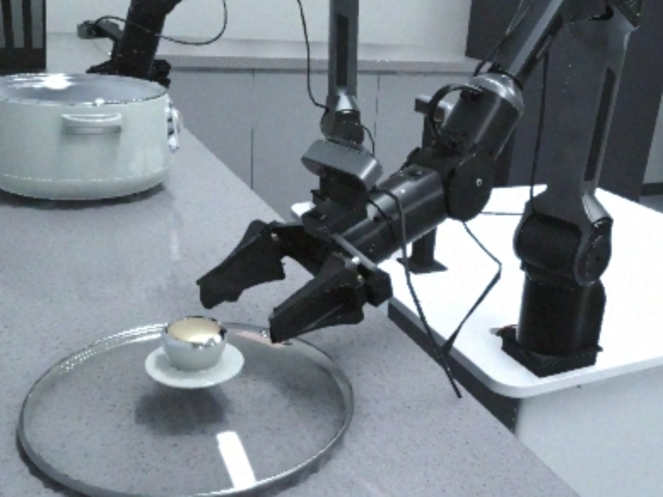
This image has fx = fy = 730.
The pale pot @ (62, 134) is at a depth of 91 centimeters.
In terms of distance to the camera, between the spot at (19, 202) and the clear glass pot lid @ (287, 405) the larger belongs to the spot at (19, 202).
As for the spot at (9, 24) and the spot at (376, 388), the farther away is the spot at (9, 24).
